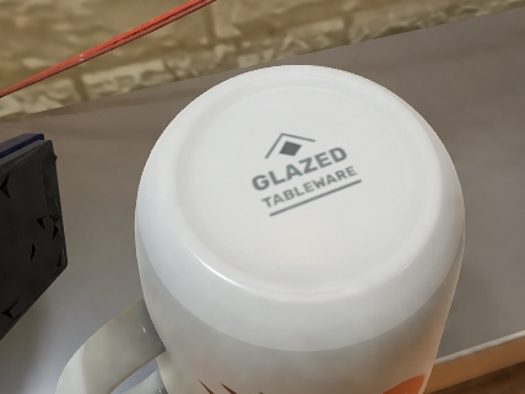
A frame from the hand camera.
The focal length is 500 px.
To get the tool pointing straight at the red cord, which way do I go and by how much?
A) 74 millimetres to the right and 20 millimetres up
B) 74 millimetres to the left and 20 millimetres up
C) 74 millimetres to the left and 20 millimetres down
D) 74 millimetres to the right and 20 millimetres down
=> B) 74 millimetres to the left and 20 millimetres up
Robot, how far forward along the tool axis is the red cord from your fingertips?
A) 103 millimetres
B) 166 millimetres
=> A) 103 millimetres
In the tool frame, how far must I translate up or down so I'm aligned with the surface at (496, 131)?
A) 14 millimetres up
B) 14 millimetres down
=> B) 14 millimetres down
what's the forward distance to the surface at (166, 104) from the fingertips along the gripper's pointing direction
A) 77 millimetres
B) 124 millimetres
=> B) 124 millimetres
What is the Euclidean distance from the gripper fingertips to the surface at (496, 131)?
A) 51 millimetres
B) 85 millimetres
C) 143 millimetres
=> C) 143 millimetres
